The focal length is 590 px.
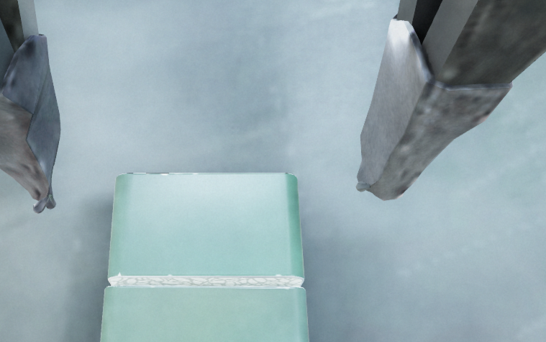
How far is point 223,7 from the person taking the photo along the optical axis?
182mm

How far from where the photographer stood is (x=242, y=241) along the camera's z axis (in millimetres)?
110

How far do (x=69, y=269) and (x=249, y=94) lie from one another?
0.228ft

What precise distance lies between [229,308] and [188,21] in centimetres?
10.3

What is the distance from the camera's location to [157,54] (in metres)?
0.172

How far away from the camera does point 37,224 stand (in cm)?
14.6

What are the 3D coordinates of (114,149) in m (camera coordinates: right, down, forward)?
(-0.044, -0.006, 0.158)

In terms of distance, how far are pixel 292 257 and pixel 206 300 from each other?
0.70 inches

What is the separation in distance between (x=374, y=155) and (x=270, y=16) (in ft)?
0.287

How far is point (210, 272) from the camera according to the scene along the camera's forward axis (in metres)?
0.107

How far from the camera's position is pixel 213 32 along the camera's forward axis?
0.177 m

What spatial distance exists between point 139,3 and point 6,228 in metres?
0.080

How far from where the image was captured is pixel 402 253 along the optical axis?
153 millimetres

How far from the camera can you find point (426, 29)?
10.2 centimetres

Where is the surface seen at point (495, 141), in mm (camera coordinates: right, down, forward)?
(60, -8, 170)

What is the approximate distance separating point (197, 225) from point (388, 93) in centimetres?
4.2

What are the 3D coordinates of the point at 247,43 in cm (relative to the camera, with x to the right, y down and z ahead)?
(-0.8, -3.8, 17.7)

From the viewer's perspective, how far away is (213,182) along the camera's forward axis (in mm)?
115
